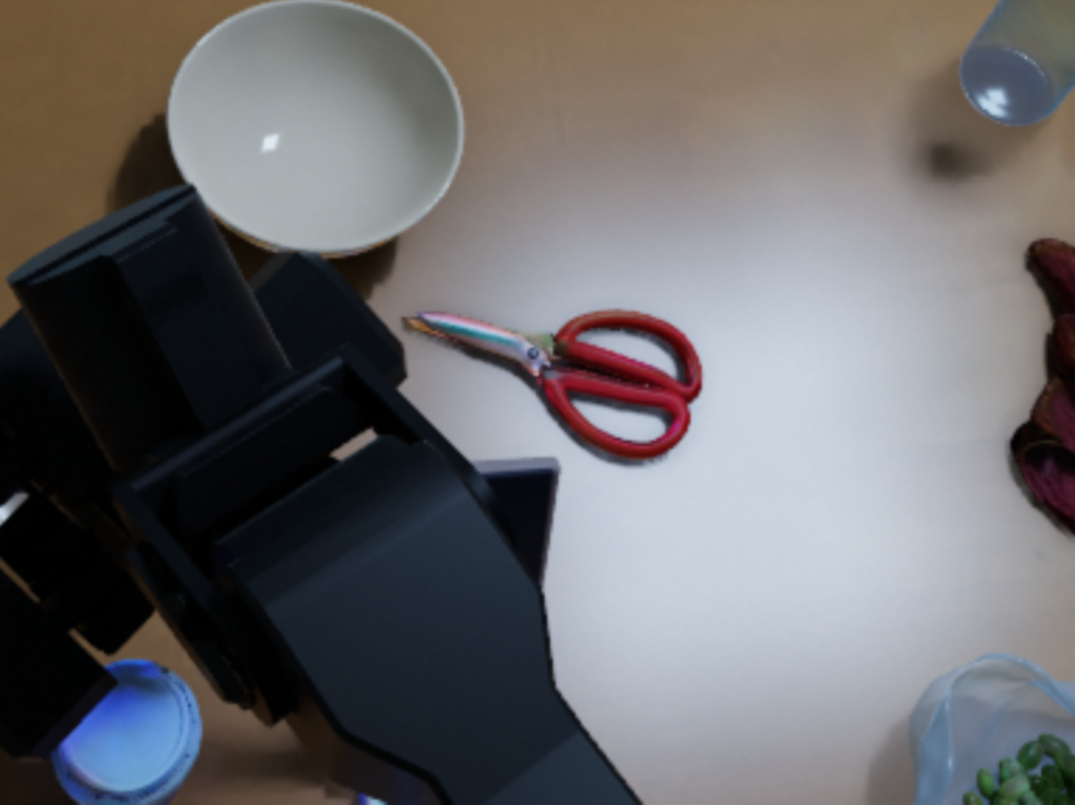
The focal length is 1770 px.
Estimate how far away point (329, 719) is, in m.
0.410
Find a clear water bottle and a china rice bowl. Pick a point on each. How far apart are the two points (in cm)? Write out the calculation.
Clear water bottle: pixel (1059, 9), depth ≈ 92.1 cm
China rice bowl: pixel (293, 85), depth ≈ 92.0 cm
Difference across the image ≈ 40.1 cm
Depth difference = 92.1 − 92.0 = 0.1 cm
Distance = √(difference across the image² + depth difference²) = √(40.1² + 0.1²) = 40.1 cm
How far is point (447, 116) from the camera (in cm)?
89.0
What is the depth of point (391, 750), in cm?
40.9
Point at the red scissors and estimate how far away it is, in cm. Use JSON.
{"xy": [663, 394], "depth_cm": 88.6}
